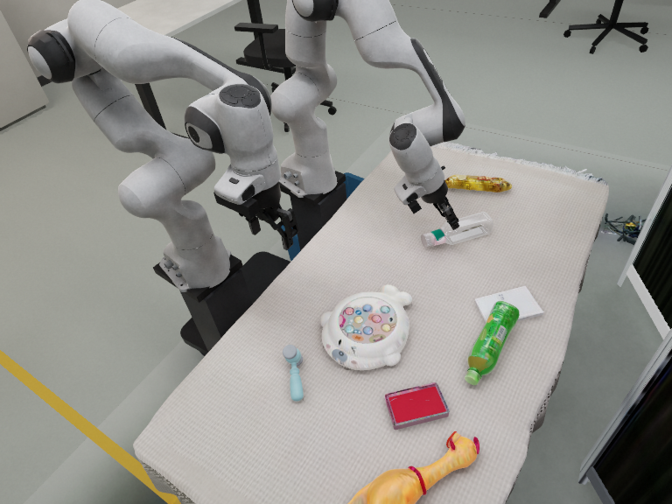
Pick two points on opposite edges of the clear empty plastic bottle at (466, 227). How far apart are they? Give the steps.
Real size: about 18.0 cm
Opposite edges: (434, 238), (492, 220)
Size in the image = sqrt((492 - 434)^2 + (238 - 220)^2) = 61 px
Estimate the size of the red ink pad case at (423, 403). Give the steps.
Real size: about 12.6 cm
Opposite edges: (388, 412), (444, 398)
Size in the image = sqrt((444 - 388)^2 + (412 - 398)^2) = 58 px
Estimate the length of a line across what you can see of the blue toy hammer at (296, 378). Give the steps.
Real size: about 12.5 cm
Opposite edges: (290, 344), (300, 399)
Size in the image = sqrt((300 - 290)^2 + (399 - 344)^2) = 56 px
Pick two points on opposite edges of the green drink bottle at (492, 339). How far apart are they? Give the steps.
Real size: about 5.8 cm
Opposite edges: (480, 333), (503, 345)
Size in the image = sqrt((503 - 480)^2 + (345 - 333)^2) = 26 px
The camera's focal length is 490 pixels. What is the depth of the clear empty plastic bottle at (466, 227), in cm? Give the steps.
Depth = focal length * real size / size in the image = 490 * 18.0 / 61 = 144.6 cm
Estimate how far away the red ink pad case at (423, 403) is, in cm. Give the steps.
Depth = focal length * real size / size in the image = 490 * 12.6 / 58 = 106.4 cm
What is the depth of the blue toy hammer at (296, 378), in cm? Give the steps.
Depth = focal length * real size / size in the image = 490 * 12.5 / 56 = 109.4 cm
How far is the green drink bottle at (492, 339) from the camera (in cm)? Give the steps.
Depth = focal length * real size / size in the image = 490 * 5.8 / 26 = 109.3 cm
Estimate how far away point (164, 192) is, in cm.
111.8
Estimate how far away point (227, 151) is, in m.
0.880
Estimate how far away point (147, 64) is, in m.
0.926
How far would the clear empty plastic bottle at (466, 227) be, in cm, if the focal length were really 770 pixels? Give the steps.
Depth = focal length * real size / size in the image = 770 * 18.0 / 61 = 227.2 cm
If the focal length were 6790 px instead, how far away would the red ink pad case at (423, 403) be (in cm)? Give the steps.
Depth = focal length * real size / size in the image = 6790 * 12.6 / 58 = 1475.1 cm
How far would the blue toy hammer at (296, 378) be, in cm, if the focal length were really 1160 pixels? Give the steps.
Depth = focal length * real size / size in the image = 1160 * 12.5 / 56 = 258.9 cm
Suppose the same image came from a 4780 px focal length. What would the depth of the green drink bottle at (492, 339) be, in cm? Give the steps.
Depth = focal length * real size / size in the image = 4780 * 5.8 / 26 = 1066.3 cm
